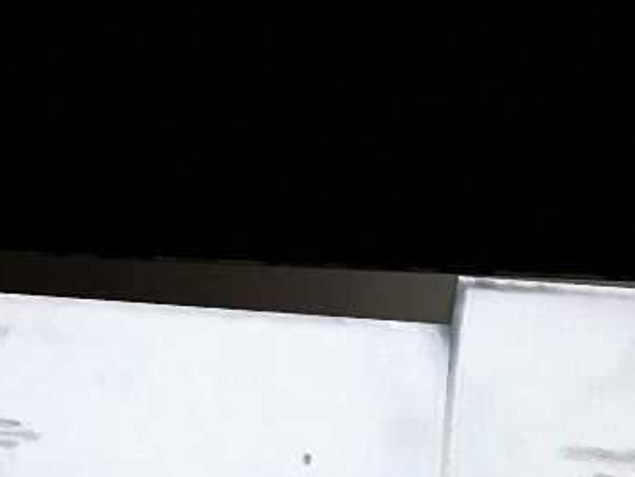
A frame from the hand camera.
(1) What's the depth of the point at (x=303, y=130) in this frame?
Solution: 0.472 metres
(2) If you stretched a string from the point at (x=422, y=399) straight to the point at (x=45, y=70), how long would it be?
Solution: 0.359 metres
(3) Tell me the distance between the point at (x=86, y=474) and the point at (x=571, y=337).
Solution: 0.081 metres
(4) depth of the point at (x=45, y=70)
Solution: 0.475 metres
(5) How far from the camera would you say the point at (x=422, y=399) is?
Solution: 0.161 metres
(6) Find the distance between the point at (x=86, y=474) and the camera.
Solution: 0.162 metres
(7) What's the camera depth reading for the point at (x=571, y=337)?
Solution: 0.160 metres
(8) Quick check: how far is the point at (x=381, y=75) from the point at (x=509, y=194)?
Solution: 0.080 metres
